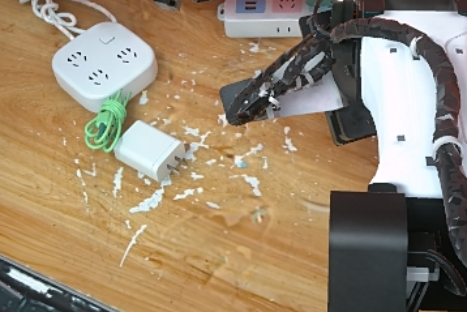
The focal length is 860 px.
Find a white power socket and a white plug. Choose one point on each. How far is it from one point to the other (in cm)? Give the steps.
White power socket: pixel (119, 54), depth ~ 96.0 cm
White plug: pixel (158, 161), depth ~ 86.5 cm
Gap in the image plane ~ 12.2 cm
Depth gap = 96.0 - 86.5 = 9.5 cm
Distance = sqrt(gap in the image plane**2 + depth gap**2) = sqrt(12.2**2 + 9.5**2) = 15.5 cm
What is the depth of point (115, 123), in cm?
90.1
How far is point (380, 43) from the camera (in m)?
0.457
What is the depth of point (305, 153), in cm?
89.2
